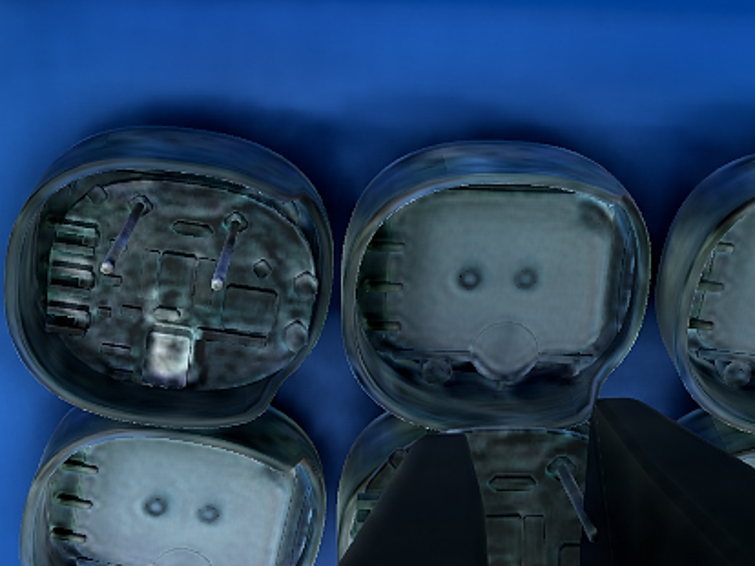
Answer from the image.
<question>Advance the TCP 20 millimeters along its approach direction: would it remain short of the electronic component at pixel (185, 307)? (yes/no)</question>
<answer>Yes</answer>
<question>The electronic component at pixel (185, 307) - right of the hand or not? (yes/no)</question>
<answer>No</answer>
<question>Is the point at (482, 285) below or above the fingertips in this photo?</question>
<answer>Above</answer>
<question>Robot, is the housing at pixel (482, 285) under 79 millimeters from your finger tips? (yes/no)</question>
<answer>Yes</answer>
